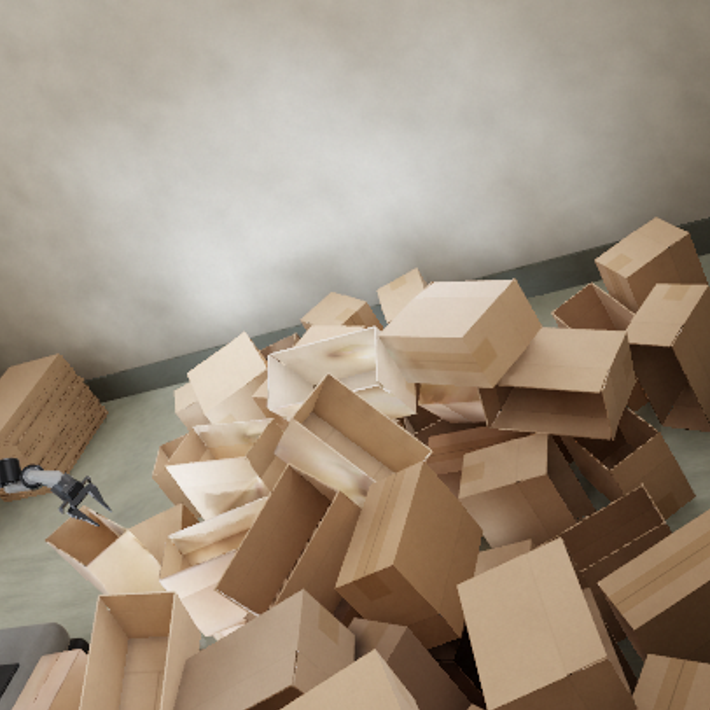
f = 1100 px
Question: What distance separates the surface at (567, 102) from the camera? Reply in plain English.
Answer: The distance from the camera to the surface at (567, 102) is 2.69 m.

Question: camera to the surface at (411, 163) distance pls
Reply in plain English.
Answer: Seen from the camera, the surface at (411, 163) lies at a depth of 2.94 m.

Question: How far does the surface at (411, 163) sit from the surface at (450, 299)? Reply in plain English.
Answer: The distance of the surface at (450, 299) from the surface at (411, 163) is about 0.81 m.

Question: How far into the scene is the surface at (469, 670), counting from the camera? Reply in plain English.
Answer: The camera sees the surface at (469, 670) at a depth of 2.14 m.

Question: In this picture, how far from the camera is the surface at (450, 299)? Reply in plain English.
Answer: The picture puts the surface at (450, 299) at a depth of 2.24 m.

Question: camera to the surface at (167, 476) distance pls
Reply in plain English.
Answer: From where the picture was taken, the surface at (167, 476) is about 3.02 m away.

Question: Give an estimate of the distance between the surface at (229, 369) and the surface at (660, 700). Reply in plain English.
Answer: Measured in 3D, the distance from the surface at (229, 369) to the surface at (660, 700) is 1.46 m.

